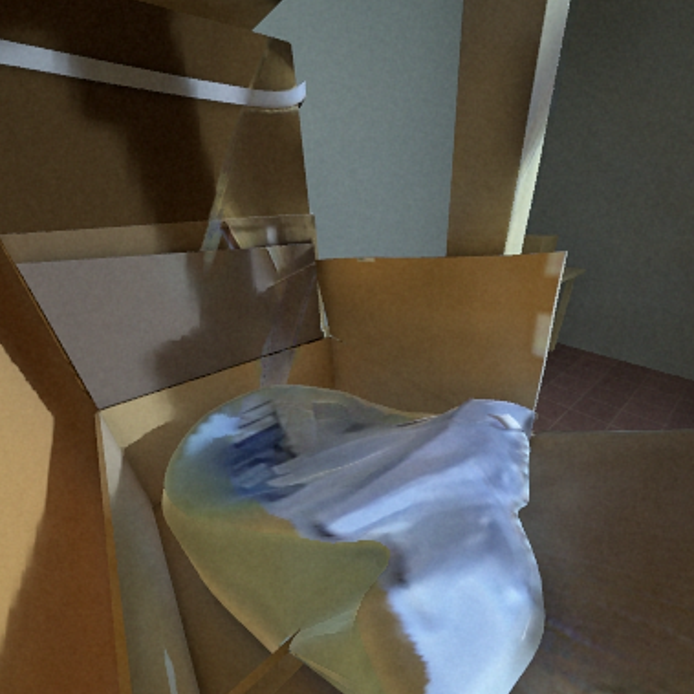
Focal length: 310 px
The spot at (466, 184) and the carton @ (127, 240) are 10.3 in apart.
The plastic bag @ (317, 544) and the spot at (506, 325) are 6.5 in apart.
The spot at (328, 185) and the spot at (323, 209) are 4.5 in apart.
The spot at (90, 54) and the spot at (193, 33) are 2.9 in apart.
